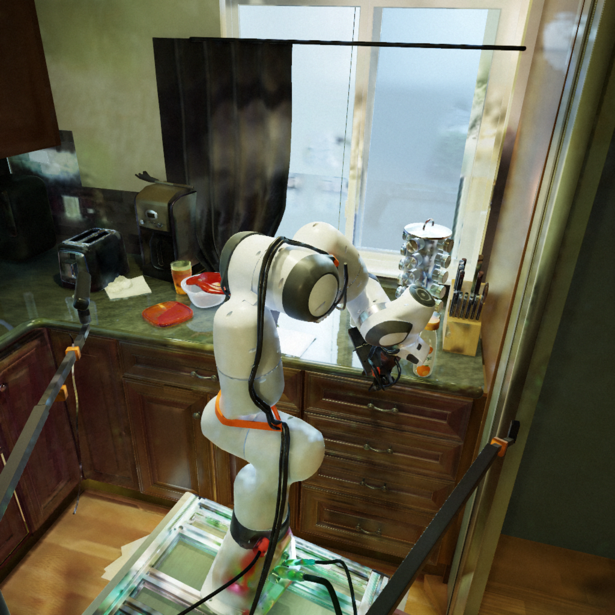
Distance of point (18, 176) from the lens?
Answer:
2.16 m.
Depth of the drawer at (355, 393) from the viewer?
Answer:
1.57 m.
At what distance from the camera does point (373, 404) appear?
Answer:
1.59 m.
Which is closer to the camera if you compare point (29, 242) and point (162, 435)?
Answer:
Point (162, 435).
